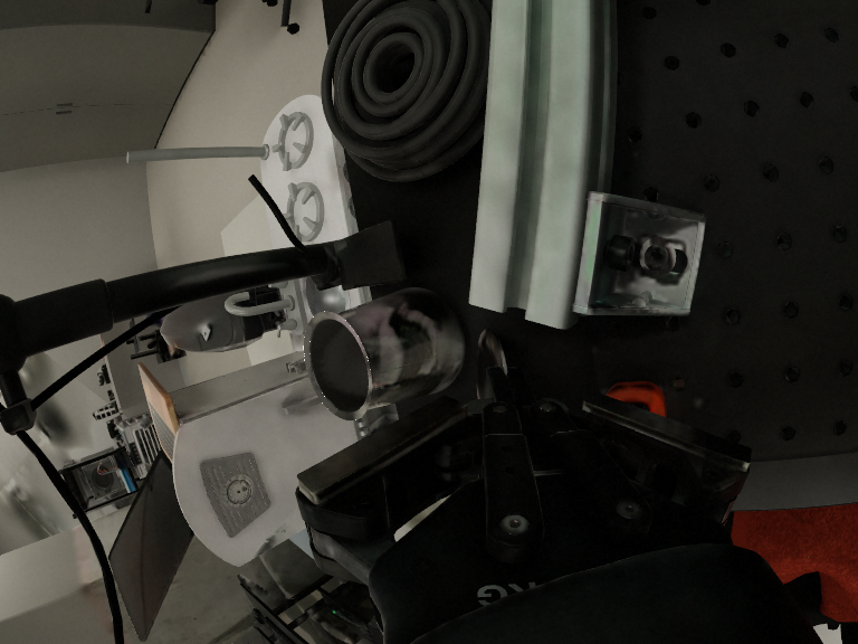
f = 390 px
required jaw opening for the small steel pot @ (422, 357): 5 cm
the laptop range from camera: 46 cm
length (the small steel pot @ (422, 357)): 8 cm
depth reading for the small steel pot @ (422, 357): 19 cm
